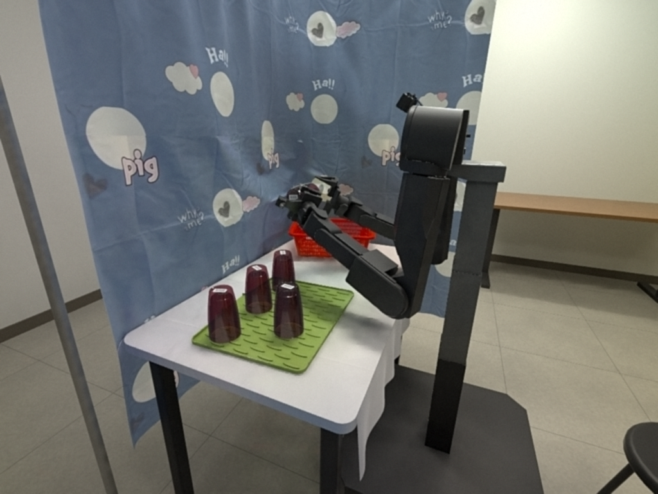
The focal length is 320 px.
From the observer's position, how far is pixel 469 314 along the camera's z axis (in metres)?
0.90

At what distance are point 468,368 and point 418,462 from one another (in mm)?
924

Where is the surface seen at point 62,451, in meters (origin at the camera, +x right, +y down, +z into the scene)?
(-1.069, 0.820, 1.290)

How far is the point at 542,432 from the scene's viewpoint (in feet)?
4.65

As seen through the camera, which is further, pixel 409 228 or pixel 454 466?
pixel 454 466

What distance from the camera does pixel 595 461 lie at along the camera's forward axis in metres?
1.29

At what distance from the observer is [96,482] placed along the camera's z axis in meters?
1.18

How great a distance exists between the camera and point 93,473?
47.63 inches

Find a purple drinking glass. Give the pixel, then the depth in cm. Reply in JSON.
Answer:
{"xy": [226, 316], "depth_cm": 74.9}

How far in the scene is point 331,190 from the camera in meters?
1.15

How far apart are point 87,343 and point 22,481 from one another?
2.888ft

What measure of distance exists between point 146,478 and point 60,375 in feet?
2.96

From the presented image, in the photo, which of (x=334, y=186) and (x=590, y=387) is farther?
(x=590, y=387)

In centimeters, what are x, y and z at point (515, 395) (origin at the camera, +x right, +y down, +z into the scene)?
(93.7, 74.7, 161.6)

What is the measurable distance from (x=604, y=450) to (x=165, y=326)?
1772 millimetres

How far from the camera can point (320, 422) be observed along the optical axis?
1.910 feet

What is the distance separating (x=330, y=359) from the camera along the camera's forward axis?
0.72 m

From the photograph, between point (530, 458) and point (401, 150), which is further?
point (530, 458)
